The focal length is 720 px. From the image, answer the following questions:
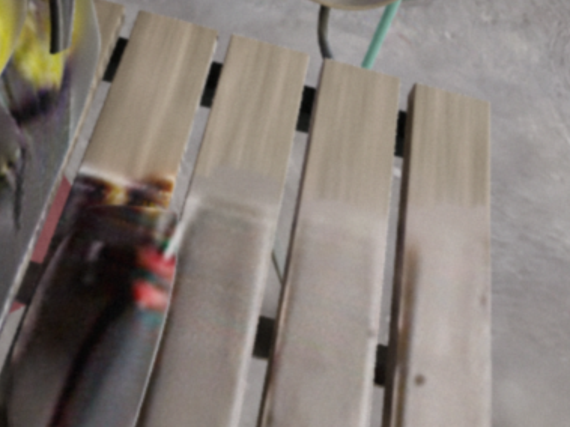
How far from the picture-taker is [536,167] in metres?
1.034

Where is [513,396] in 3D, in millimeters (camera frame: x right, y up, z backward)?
(264, -212, -838)

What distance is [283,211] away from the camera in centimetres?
90.6

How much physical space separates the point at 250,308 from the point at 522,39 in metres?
0.943

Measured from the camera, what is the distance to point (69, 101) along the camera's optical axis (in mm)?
383

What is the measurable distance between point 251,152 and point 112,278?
0.416ft

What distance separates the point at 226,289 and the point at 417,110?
0.612ft

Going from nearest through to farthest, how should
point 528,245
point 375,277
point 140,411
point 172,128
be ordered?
point 140,411
point 375,277
point 172,128
point 528,245

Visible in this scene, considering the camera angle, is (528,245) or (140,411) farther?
(528,245)

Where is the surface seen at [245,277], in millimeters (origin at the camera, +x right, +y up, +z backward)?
(-21, -34, -386)

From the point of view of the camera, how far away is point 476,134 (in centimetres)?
47.6

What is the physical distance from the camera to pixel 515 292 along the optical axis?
915 mm

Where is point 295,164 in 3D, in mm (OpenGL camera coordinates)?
(13, 64, -948)

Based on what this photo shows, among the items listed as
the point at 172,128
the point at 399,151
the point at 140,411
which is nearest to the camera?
the point at 140,411

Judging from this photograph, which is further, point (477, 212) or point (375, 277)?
point (477, 212)

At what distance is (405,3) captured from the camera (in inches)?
45.47

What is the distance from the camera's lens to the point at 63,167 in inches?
16.02

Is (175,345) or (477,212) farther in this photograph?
(477,212)

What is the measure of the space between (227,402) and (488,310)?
0.518 feet

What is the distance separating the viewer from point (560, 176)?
3.393 feet

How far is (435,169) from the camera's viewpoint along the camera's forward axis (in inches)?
17.83

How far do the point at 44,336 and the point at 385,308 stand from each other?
1.928 feet

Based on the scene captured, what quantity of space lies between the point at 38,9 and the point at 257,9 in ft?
2.487
